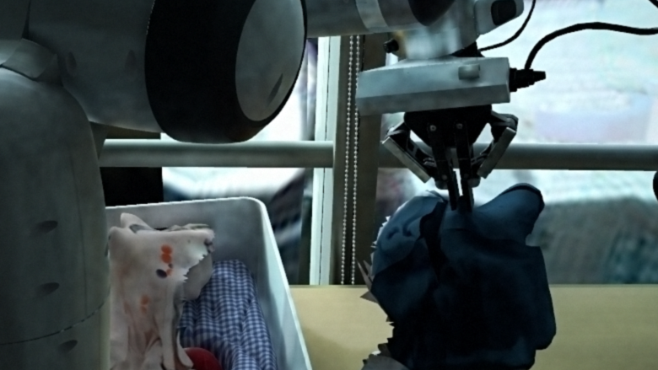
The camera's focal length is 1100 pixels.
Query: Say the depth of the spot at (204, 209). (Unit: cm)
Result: 143.9 cm
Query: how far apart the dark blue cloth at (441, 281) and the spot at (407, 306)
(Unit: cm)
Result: 5.3 cm
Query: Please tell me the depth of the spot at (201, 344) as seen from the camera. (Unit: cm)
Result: 133.8 cm
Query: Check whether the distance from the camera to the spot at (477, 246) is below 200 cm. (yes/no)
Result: Yes
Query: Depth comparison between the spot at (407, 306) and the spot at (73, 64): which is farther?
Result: The spot at (407, 306)
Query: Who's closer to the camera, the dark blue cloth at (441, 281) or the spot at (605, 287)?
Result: The dark blue cloth at (441, 281)
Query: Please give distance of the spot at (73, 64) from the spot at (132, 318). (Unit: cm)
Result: 78.8 cm
